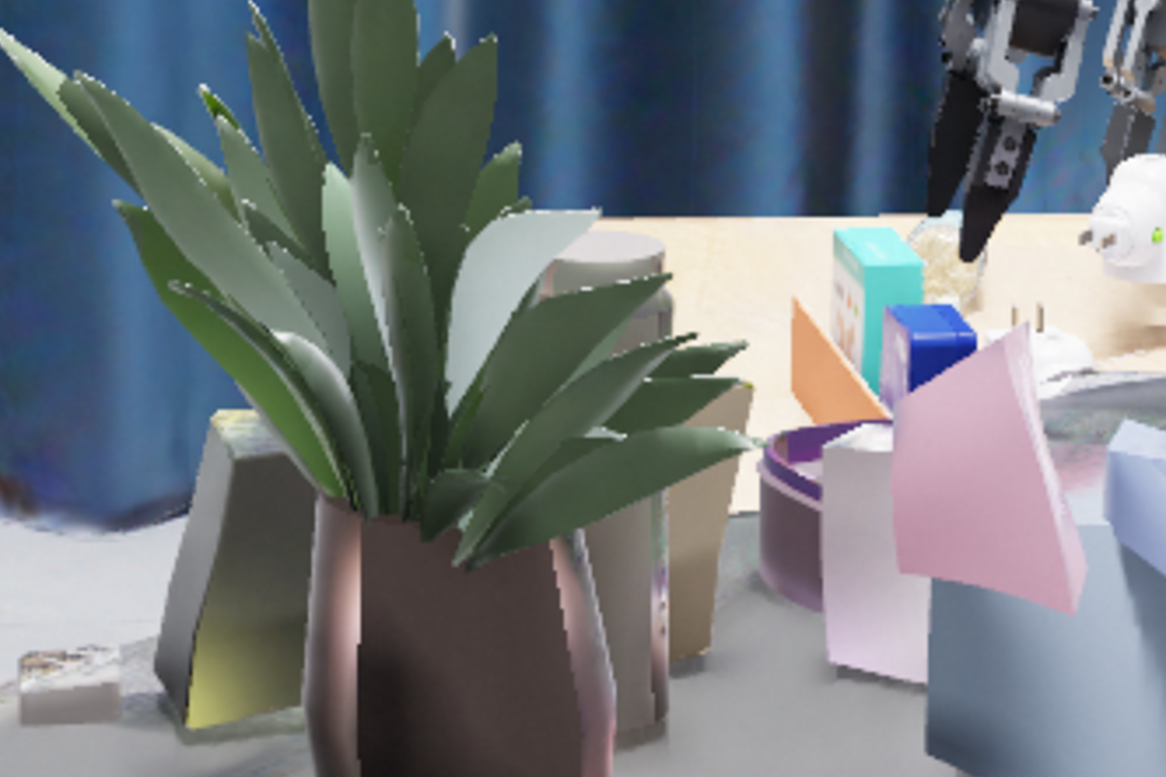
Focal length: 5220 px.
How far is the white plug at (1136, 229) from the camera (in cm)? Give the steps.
Real size ≈ 6.1 cm
Edges: (1136, 158), (1136, 283)
Size in the image = 283 − 158 = 125 px
Depth = focal length × real size ÷ size in the image = 5220 × 6.1 ÷ 125 = 254.7 cm
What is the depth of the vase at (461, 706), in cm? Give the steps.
Real size ≈ 10.0 cm
Edges: (301, 696), (615, 717)
Size in the image = √((615 − 301)² + (717 − 696)²) = 315 px
Depth = focal length × real size ÷ size in the image = 5220 × 10.0 ÷ 315 = 165.7 cm
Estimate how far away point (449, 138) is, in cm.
157.9
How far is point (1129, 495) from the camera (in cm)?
170.7
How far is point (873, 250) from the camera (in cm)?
234.3
